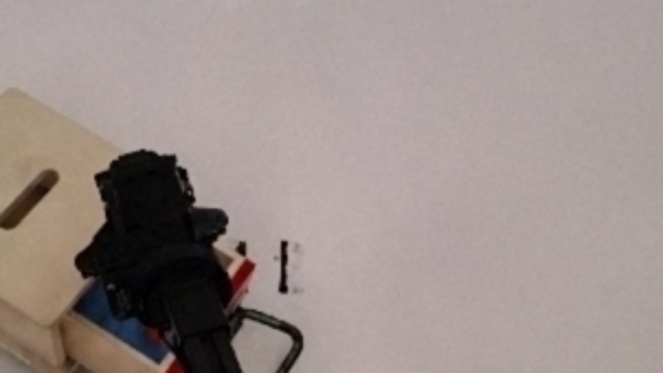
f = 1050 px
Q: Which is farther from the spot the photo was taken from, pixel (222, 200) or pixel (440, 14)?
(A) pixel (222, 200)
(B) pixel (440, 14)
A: B
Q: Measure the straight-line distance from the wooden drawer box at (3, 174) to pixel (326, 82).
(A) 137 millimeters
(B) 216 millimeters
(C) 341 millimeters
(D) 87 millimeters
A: C
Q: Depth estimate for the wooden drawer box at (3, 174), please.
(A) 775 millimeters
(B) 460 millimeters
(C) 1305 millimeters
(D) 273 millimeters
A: A
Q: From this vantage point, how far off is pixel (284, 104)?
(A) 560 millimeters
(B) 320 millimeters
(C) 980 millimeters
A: C
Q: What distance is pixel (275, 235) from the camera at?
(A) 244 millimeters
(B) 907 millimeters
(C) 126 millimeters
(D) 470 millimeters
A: B
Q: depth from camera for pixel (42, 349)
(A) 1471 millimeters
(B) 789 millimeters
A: B
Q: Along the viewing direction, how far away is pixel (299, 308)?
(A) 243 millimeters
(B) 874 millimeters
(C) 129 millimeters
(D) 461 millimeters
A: B
